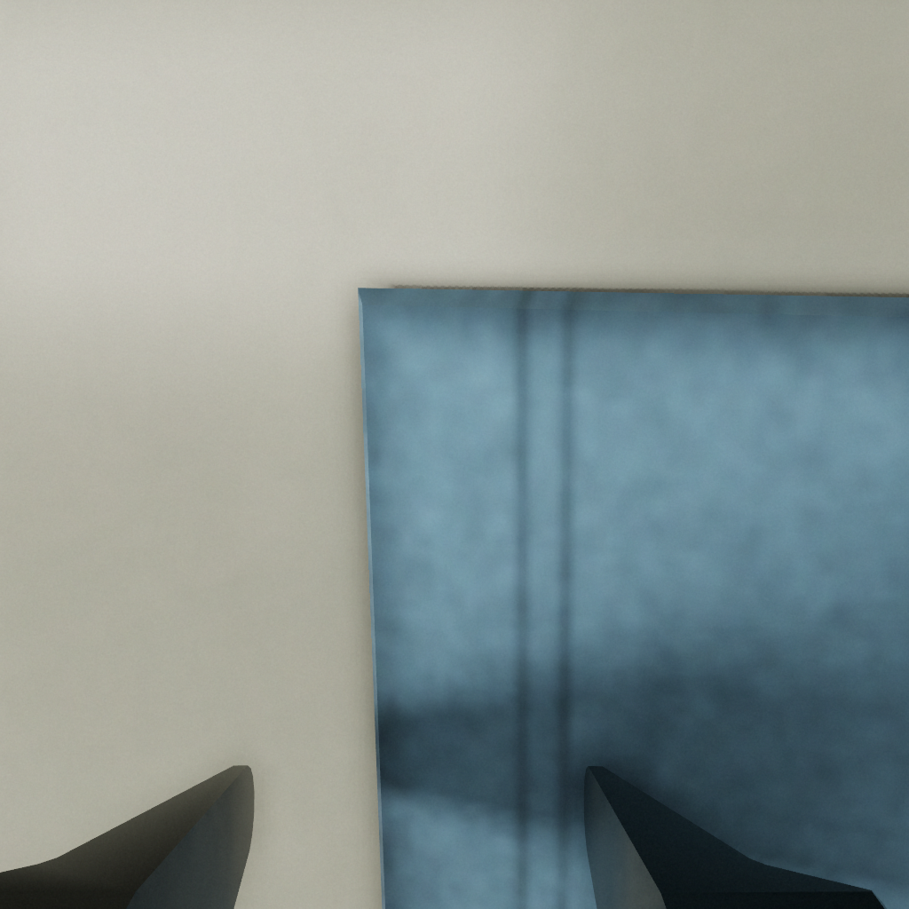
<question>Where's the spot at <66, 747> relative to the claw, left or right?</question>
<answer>left</answer>
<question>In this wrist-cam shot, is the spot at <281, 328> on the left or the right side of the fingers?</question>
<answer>left</answer>
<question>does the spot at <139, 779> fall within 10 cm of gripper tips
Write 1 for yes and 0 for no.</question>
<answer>1</answer>
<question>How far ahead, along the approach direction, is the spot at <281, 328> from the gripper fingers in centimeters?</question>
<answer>1.0 cm</answer>
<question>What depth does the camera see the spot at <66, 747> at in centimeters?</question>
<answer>12.1 cm</answer>
